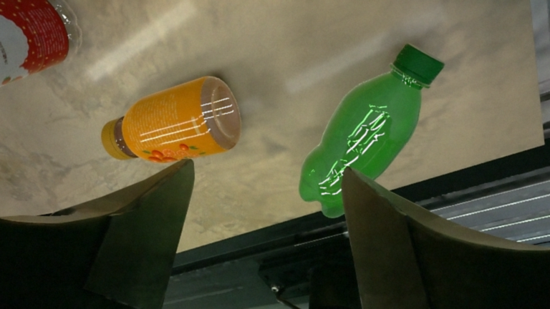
Prompt: depth from camera for the orange plastic bottle at 157,134
I need it in mm. Format: JSON
Response: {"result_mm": 218}

Prompt: is the green plastic bottle at 385,119 behind the point at 192,245 depth-wise
Format: JSON
Response: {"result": false}

Prompt: Tell me which of the point at 442,260 and the point at 175,141 is more distant from the lens. Format: JSON
Response: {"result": "point at 175,141"}

Prompt: How far back from the lens is the point at 200,46 in mm? Format: JSON
Response: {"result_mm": 238}

Prompt: How far off is the orange plastic bottle at 157,134 from the green plastic bottle at 385,119 in mm? Format: JSON
Response: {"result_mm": 170}

Prompt: distance from camera to the point at 517,184 in mm? Format: JSON
Response: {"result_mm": 272}

Prompt: Camera-wise, the point at 104,305 or the point at 90,182, which is closer? Format: JSON
Response: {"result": "point at 104,305"}

